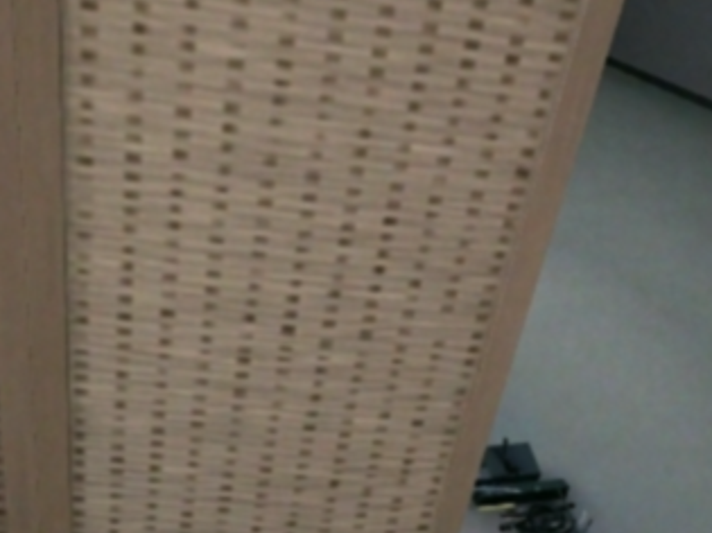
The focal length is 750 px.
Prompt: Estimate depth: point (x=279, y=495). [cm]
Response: Approximately 89.0 cm

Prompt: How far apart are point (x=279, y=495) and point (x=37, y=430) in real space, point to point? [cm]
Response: Approximately 27.6 cm

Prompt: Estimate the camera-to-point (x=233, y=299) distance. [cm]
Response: Approximately 76.2 cm

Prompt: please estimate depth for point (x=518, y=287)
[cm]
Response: Approximately 78.2 cm

